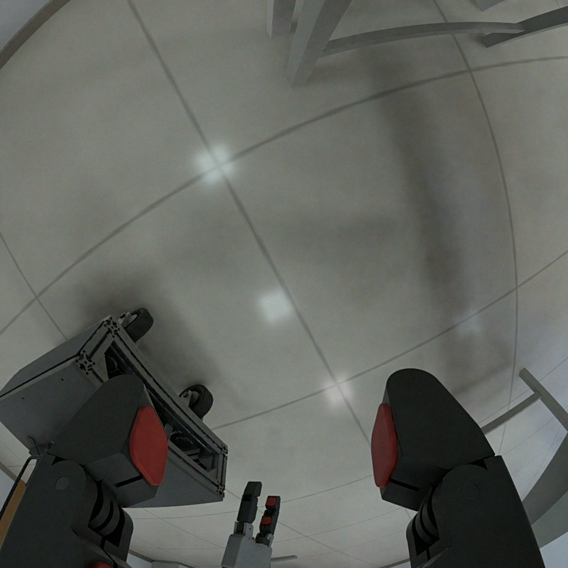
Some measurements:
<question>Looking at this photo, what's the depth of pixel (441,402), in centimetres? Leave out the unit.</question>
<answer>9.8</answer>
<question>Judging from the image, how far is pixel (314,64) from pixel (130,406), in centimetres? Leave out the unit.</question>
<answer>61.5</answer>
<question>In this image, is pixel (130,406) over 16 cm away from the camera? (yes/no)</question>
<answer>No.</answer>
